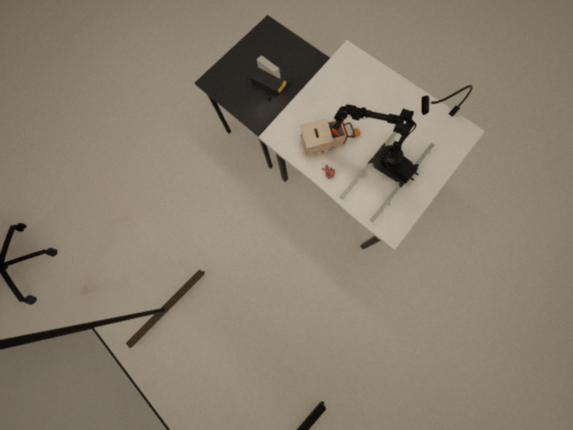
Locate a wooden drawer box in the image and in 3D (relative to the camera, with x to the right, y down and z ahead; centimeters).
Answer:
(322, 135), at (20.2, -44.1, 150.3)

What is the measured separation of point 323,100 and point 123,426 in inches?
74.25

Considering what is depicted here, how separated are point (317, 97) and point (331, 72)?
20.3 centimetres

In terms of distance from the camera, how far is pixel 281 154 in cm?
161.6

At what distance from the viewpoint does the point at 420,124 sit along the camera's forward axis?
5.240 ft

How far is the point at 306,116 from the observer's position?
1.66 m

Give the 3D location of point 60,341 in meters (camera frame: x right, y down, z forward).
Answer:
(-0.972, 0.544, 1.161)

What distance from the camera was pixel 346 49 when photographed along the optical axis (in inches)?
69.12

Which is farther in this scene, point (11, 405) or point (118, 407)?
point (118, 407)

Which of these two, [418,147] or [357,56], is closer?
[418,147]

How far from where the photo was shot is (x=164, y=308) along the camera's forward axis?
208.3 cm

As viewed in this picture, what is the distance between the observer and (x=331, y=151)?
5.238ft

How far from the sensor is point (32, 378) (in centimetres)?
95.9

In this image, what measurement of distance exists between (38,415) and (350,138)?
5.850 feet

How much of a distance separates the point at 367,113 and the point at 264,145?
910mm

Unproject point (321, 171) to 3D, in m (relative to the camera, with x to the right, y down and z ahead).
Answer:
(0.206, -0.253, 1.572)

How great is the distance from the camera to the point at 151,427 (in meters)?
1.18
